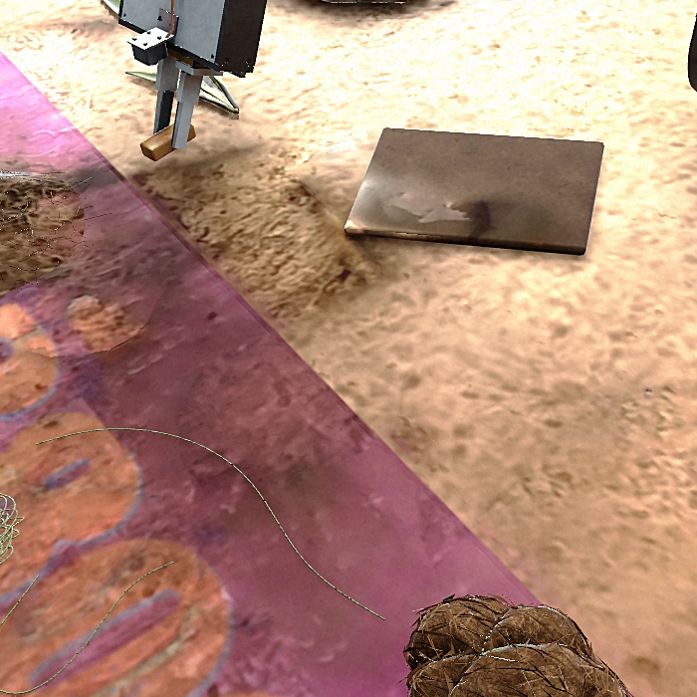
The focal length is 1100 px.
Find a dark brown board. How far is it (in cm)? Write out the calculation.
Position in the image: (549, 175)
Edges: (363, 178), (595, 198)
Size in pixels = √((595 - 363)² + (198 - 178)²) = 233 px
True size ≈ 23.4 cm
Distance from the camera = focal length · true size / size in pixels = 1100 · 23.4 / 233 = 110.5 cm
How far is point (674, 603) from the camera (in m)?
0.79
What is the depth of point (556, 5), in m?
1.33
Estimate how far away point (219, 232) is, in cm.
110.3
